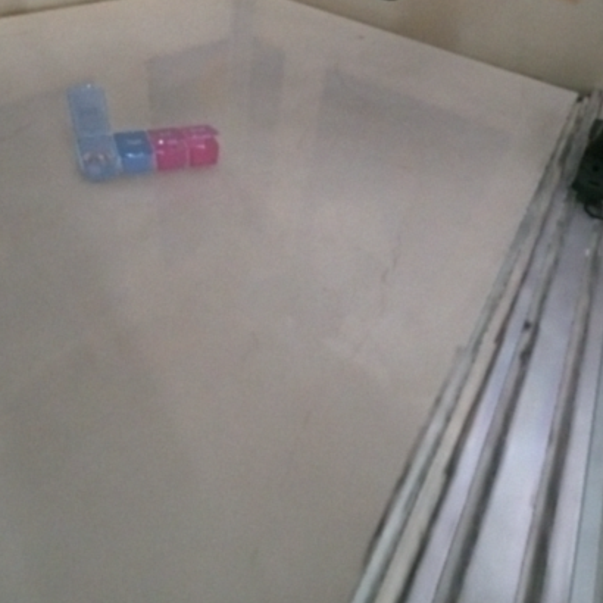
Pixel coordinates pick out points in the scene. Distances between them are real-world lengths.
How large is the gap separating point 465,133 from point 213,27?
42.9cm

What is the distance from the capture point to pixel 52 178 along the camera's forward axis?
0.36 m

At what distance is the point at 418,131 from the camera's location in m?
0.51

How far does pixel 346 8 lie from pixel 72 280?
2.728ft

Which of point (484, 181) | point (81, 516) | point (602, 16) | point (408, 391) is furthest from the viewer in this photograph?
point (602, 16)

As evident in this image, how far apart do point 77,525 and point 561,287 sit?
0.35m

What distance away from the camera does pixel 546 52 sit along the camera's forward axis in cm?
71.8

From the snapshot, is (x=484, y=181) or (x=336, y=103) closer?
(x=484, y=181)

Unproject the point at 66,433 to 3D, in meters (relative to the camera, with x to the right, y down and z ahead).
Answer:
(-0.117, 0.063, 0.232)

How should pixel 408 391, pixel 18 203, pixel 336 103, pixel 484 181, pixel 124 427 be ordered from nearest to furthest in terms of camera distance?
pixel 124 427 → pixel 408 391 → pixel 18 203 → pixel 484 181 → pixel 336 103

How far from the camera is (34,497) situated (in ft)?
0.70

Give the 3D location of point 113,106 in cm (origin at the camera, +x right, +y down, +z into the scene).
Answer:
(-20.0, -20.8, 44.7)

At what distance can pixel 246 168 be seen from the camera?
16.05 inches

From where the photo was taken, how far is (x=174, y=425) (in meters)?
0.24

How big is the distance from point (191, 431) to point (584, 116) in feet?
2.23

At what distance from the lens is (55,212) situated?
1.085ft

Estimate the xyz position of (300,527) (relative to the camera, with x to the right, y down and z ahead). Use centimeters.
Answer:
(-0.1, 10.1, 22.4)

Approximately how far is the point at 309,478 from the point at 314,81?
1.650 feet

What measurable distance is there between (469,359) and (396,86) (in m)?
0.44

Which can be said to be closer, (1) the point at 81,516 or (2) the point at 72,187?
(1) the point at 81,516

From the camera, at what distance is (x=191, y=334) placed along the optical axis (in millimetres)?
280

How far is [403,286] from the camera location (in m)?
0.34

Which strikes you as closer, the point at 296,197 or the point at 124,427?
the point at 124,427
